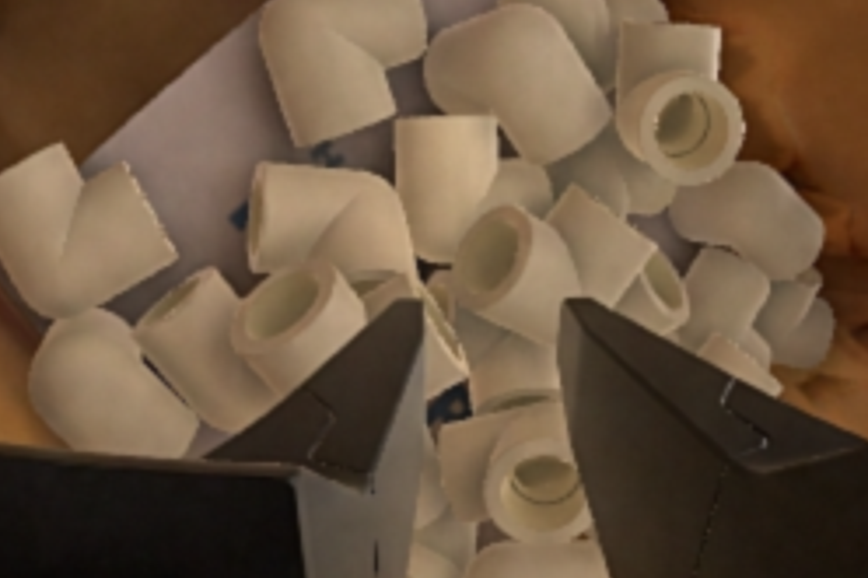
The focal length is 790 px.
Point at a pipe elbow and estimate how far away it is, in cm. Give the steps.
Location: (551, 75)
Edge pixels: (469, 18), (557, 160)
Size in the image = √((557 − 469)² + (160 − 18)²) = 167 px
Actual size ≈ 5.2 cm
Distance from the camera = focal length × actual size / size in the image = 790 × 5.2 / 167 = 24.6 cm
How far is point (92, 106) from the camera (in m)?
0.339
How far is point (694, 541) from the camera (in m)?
0.064
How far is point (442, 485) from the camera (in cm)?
23.1
